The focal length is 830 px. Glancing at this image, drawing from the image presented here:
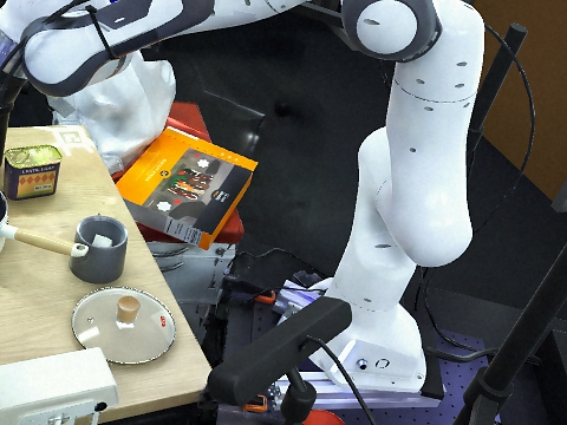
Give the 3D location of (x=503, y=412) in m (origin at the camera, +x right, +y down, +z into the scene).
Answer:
(0.393, 0.357, 1.484)

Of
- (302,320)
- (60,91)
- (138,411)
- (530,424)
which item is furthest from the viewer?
(530,424)

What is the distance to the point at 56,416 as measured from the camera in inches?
45.30

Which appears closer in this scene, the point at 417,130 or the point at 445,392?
the point at 417,130

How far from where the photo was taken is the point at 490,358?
1587mm

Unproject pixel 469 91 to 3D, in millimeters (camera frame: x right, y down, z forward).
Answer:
(236, -153, 1052)

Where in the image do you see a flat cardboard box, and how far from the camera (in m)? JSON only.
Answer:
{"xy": [181, 200], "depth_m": 1.888}

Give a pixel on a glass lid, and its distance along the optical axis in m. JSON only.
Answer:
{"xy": [106, 325], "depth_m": 1.307}

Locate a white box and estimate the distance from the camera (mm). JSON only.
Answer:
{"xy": [21, 391], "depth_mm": 1128}

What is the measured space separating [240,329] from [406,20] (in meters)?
0.711

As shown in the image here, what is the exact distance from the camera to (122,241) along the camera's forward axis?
139.4 cm

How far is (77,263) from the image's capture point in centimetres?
139.2

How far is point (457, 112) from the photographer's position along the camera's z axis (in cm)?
106.5

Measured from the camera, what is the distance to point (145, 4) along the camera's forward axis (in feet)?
3.149

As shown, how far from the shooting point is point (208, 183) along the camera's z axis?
77.64 inches

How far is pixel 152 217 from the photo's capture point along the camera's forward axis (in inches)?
72.31

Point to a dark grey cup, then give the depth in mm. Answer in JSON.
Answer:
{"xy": [86, 268], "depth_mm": 1387}

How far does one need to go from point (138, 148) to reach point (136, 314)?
0.767m

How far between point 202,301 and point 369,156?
3.095 feet

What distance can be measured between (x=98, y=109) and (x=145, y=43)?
0.936 m

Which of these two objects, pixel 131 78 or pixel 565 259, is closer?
pixel 565 259
